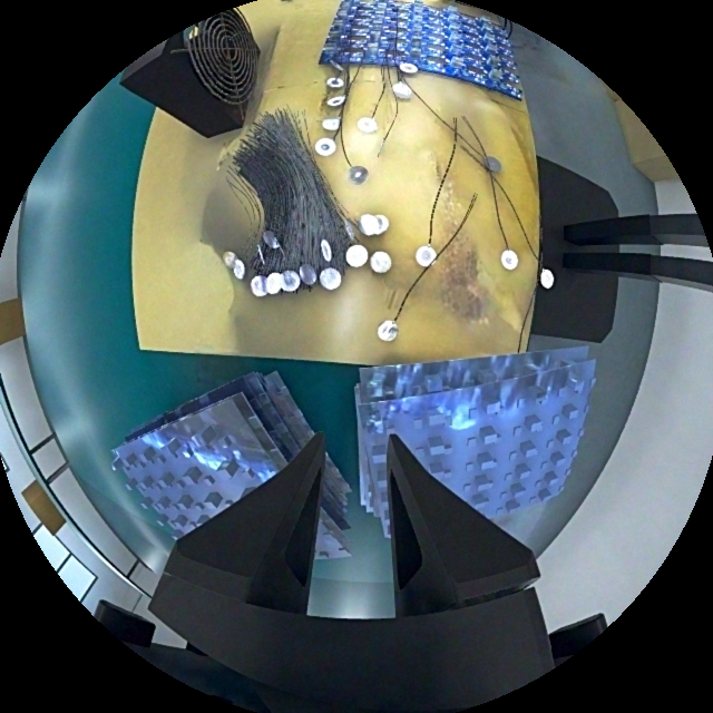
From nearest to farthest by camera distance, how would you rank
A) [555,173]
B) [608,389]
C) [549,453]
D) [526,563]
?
1. [526,563]
2. [549,453]
3. [555,173]
4. [608,389]

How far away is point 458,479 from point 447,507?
150 millimetres

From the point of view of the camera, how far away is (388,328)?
19.3 cm

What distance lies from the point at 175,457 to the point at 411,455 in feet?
0.519

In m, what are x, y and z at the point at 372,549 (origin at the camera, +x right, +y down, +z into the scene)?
(0.023, 0.279, 0.293)

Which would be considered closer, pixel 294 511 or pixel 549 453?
pixel 294 511

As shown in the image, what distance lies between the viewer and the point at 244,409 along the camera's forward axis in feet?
0.445

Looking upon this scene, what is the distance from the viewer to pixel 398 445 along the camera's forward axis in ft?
0.294

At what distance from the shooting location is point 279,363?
21.2 centimetres

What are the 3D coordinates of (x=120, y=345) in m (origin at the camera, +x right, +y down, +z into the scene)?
(-0.292, -0.013, 0.220)

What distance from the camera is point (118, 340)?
21.8 cm

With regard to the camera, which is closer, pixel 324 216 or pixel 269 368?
pixel 324 216

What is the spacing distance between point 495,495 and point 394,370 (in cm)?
15.2

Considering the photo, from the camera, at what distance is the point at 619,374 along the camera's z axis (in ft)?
3.012

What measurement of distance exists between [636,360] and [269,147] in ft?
6.396

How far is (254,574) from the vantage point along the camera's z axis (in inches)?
1.16

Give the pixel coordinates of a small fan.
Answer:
(226, 98)

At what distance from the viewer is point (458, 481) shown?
17.6 cm
